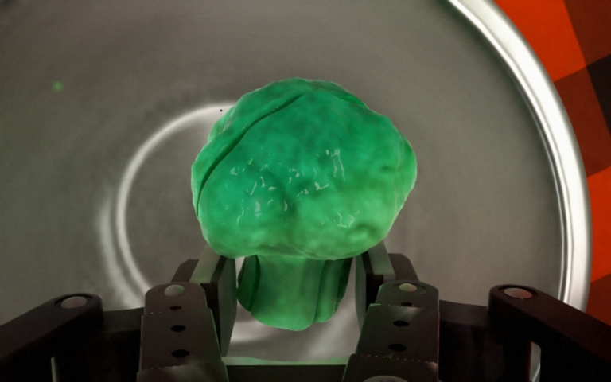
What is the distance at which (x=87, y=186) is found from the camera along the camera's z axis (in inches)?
9.62

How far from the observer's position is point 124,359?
13.5 cm

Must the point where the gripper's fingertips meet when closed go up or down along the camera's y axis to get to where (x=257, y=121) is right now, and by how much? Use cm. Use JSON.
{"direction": "up", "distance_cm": 3.5}

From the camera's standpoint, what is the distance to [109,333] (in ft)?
0.44

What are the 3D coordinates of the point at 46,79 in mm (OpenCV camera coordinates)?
(-78, -34, 207)

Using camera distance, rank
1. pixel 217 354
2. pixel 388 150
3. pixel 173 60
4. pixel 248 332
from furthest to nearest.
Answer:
pixel 248 332
pixel 173 60
pixel 388 150
pixel 217 354

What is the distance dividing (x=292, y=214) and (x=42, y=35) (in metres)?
0.09

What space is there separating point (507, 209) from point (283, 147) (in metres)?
0.09

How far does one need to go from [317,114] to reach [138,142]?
11.6 centimetres

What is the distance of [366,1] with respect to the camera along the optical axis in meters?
0.19

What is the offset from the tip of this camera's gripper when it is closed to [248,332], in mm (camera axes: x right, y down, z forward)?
(-19, 35, 76)

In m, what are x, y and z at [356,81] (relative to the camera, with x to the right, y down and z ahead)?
(0.017, -0.037, 0.233)

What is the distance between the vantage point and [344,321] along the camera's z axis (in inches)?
10.28

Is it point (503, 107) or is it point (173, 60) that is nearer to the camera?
point (503, 107)

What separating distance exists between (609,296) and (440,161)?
0.10 metres

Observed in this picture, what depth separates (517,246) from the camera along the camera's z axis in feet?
0.68

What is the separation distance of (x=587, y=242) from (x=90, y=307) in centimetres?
13.2

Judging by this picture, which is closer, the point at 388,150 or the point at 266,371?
the point at 266,371

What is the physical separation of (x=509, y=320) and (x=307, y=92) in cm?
6.6

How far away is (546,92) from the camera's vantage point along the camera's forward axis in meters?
0.18

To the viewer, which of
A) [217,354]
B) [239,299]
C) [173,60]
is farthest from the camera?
[173,60]

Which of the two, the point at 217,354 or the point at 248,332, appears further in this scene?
the point at 248,332

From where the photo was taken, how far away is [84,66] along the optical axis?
0.704 feet

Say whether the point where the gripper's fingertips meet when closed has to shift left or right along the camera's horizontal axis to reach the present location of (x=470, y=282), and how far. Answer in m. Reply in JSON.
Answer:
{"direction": "right", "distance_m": 0.057}

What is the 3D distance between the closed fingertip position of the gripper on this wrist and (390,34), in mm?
72

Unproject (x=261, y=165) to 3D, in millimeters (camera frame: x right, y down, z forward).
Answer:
(-9, -5, 145)

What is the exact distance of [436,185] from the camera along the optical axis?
236mm
